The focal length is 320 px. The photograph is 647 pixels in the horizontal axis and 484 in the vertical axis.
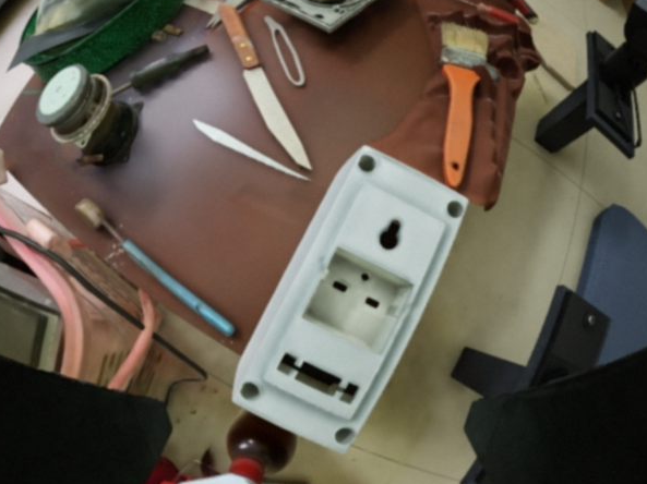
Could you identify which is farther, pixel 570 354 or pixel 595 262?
pixel 595 262

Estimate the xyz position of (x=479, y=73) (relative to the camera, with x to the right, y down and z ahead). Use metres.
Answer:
(0.164, -0.177, 0.278)

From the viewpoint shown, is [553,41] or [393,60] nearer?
[393,60]

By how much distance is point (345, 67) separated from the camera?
0.298m

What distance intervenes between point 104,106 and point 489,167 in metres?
0.358

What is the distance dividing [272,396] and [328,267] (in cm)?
7.6

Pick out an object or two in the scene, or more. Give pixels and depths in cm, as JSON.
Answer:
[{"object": "orange paint brush", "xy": [467, 47], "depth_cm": 28.7}, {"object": "white bag", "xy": [59, 9], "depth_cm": 23.2}, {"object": "light grey speaker", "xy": [351, 252], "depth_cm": 15.5}, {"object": "wooden handled knife", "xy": [238, 32], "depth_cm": 29.1}]

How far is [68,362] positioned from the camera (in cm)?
18.3

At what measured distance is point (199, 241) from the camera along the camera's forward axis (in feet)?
0.877

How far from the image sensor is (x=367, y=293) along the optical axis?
0.577 feet

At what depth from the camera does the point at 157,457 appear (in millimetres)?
64

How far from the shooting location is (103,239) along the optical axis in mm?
266

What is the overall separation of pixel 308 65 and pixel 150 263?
0.809 ft

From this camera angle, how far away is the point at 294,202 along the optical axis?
0.274 m

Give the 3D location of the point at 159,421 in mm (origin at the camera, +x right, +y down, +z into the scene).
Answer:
(-45, 49, 70)

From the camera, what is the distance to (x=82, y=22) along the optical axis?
0.272m

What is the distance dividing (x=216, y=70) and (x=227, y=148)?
10.1cm

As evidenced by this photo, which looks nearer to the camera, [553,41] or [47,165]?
[47,165]
